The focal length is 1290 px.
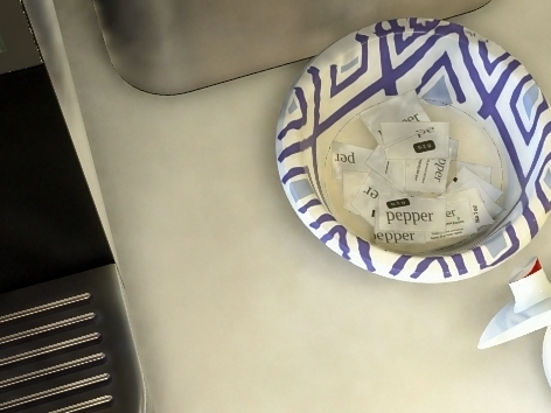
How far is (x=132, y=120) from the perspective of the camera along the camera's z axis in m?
0.727

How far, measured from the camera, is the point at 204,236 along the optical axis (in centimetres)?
69.0

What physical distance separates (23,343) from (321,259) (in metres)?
0.157

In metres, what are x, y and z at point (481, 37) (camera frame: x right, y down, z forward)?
(0.112, -0.092, 0.696)

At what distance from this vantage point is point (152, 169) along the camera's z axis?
2.333ft

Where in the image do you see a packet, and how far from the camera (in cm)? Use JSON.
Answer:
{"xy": [398, 105], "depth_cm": 71.7}

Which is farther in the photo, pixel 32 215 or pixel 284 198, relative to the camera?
pixel 284 198

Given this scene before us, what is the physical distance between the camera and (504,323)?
601 mm

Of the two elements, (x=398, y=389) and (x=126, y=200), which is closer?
(x=398, y=389)

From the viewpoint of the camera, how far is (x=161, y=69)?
2.326ft

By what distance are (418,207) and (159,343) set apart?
0.152 m

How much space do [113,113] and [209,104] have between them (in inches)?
2.09

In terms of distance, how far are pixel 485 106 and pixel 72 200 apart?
244 mm

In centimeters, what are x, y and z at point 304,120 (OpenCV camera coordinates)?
(1.5, -4.5, 68.3)

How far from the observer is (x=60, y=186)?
1.877 feet

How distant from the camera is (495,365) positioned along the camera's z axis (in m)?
0.648

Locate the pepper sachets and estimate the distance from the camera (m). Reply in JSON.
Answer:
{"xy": [378, 170], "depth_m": 0.697}

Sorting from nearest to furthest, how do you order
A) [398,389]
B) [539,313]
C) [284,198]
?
[539,313]
[398,389]
[284,198]

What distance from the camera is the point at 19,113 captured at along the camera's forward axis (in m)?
0.518
